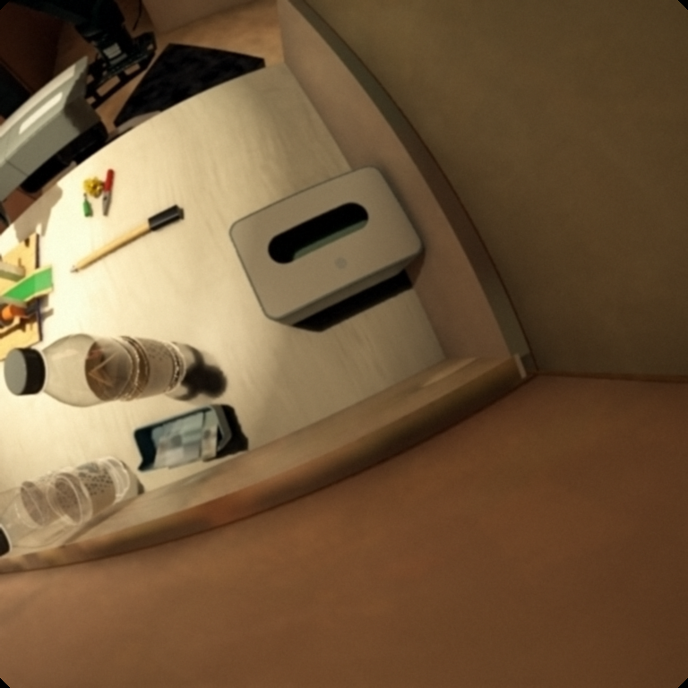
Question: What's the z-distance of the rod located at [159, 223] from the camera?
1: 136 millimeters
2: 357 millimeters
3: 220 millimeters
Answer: 2

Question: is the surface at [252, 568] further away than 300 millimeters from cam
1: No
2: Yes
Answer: 1

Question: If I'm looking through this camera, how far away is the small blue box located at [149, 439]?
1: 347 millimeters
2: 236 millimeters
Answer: 1

